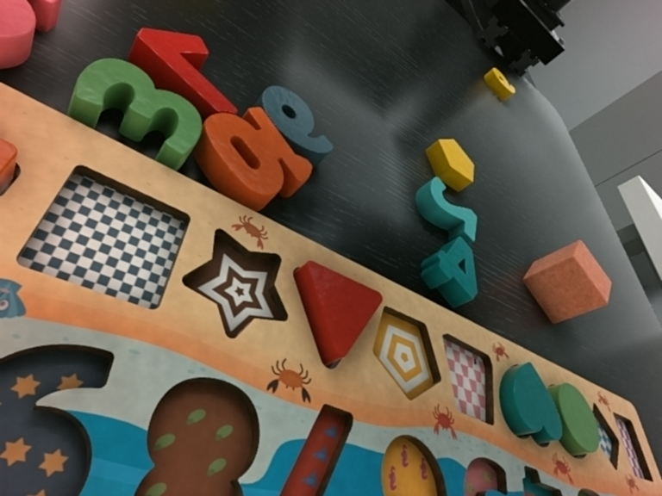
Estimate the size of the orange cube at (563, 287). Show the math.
Physical size: about 4.6 cm
Edge pixels: (539, 304), (598, 263)
Apparent size = sqrt((598 - 539)^2 + (304 - 263)^2) = 72 px
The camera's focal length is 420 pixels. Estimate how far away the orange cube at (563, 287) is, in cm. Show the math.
Distance = focal length * physical size / apparent size = 420 * 4.6 / 72 = 26.8 cm
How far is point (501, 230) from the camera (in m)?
0.296
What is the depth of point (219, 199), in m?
0.144
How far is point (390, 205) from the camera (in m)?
0.222
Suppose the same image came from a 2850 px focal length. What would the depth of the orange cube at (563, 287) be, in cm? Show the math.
Distance = focal length * physical size / apparent size = 2850 * 4.6 / 72 = 182.1 cm
